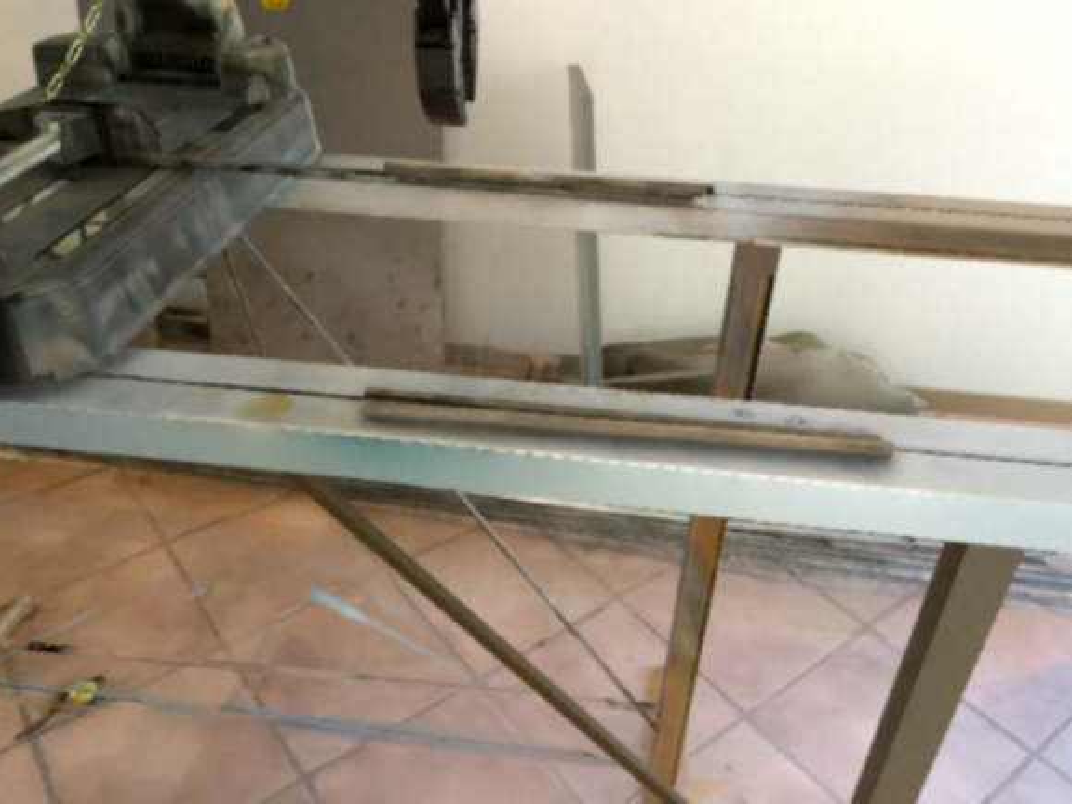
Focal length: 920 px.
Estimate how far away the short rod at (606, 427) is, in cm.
47.3
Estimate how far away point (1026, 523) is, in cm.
44.7
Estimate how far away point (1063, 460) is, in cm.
46.7
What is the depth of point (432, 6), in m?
0.577
